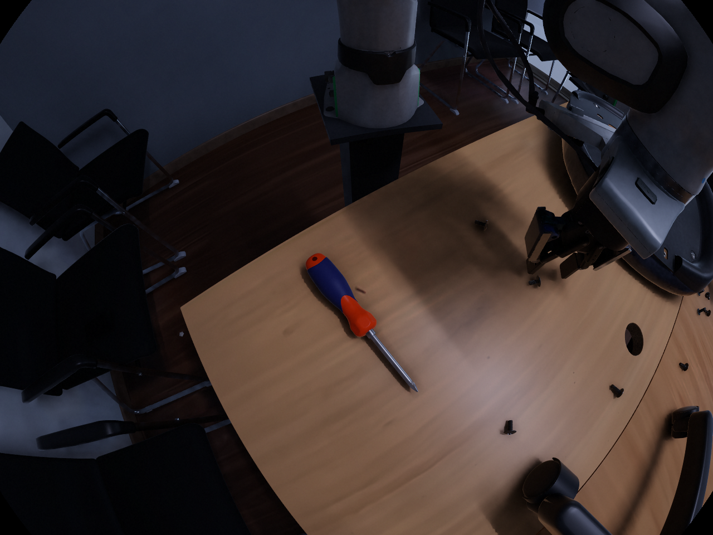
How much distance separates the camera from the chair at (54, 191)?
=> Approx. 73.8 centimeters.
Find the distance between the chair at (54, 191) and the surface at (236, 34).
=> Approx. 113.1 centimeters.
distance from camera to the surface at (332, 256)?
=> Approx. 35.4 centimeters.
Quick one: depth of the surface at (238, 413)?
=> Approx. 27.6 centimeters.
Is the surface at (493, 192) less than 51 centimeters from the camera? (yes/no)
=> Yes.
